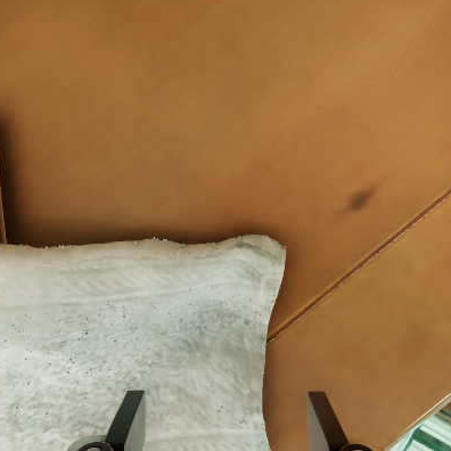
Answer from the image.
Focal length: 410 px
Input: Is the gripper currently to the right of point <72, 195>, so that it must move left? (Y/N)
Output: Y.
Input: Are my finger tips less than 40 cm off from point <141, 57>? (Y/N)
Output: Y.
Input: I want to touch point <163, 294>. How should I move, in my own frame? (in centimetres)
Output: 2.8 cm left, 4.4 cm up, 0.8 cm forward.
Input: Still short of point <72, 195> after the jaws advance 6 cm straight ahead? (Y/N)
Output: N.
